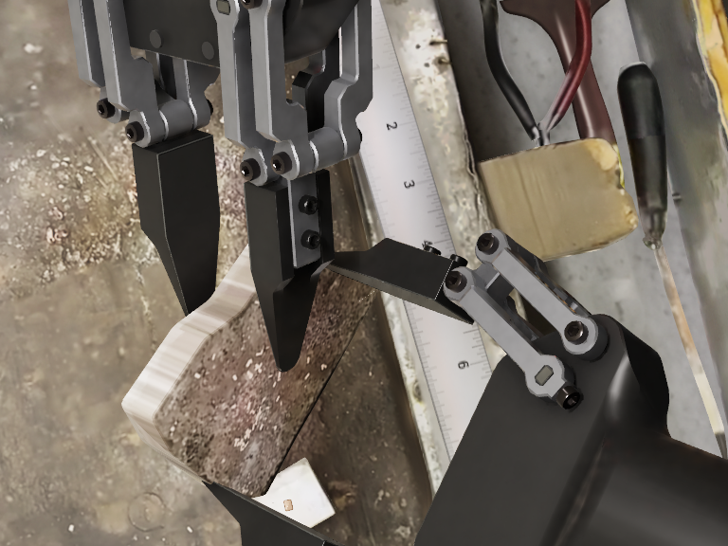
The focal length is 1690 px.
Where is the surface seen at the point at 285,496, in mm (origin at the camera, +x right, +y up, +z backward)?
(-28, -81, -613)

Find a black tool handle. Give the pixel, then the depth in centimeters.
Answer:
(646, 172), 90.7 centimeters

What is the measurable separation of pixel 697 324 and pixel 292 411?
44.9cm

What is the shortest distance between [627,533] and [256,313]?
0.14m

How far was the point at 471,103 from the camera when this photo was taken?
92.4cm

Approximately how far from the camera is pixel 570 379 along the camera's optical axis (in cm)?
41.7

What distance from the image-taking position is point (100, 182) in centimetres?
64.2

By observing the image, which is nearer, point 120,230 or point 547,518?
point 547,518

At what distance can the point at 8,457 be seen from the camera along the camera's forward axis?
2.018 feet

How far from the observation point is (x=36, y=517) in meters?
0.61

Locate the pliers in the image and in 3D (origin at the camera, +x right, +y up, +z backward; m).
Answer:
(507, 84), at (0.078, 0.102, -0.916)

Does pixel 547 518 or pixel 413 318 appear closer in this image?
pixel 547 518

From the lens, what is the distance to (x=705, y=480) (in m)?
0.38

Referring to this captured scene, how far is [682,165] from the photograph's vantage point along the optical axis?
90.5 centimetres

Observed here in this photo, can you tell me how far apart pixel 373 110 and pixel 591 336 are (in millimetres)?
287

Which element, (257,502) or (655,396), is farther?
(257,502)

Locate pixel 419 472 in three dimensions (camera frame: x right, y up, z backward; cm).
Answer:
(2.1, -7.4, -62.7)

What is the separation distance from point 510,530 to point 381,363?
22.4cm

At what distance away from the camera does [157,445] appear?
474 mm
